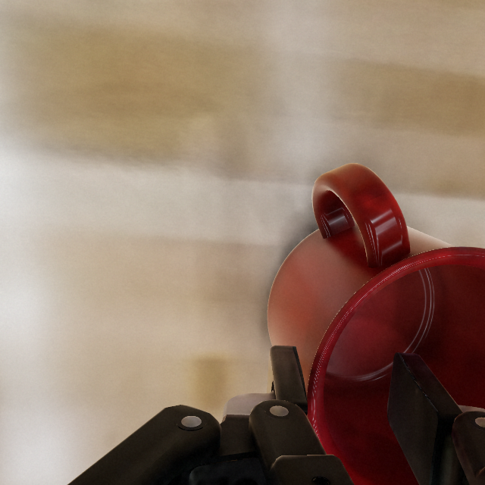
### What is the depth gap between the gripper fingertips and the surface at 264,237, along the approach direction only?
77 millimetres

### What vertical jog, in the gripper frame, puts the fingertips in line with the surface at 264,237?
up: 26 millimetres

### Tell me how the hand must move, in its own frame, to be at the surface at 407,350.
right: 45 millimetres; down: 28 millimetres; forward: 82 millimetres

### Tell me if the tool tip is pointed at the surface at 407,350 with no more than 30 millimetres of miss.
no

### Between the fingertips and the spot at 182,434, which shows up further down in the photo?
the spot at 182,434

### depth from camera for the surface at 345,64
224 millimetres

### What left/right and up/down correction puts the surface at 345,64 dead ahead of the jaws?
right: 12 millimetres; up: 95 millimetres

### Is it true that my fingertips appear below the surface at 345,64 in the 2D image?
yes

